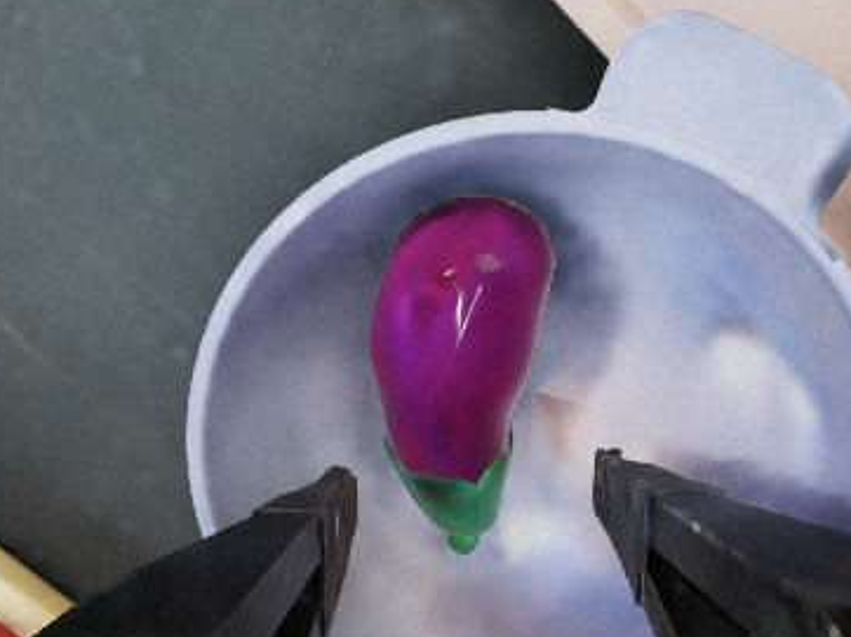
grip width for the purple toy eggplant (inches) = 1.3
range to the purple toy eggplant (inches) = 5.5
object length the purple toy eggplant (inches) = 2.6
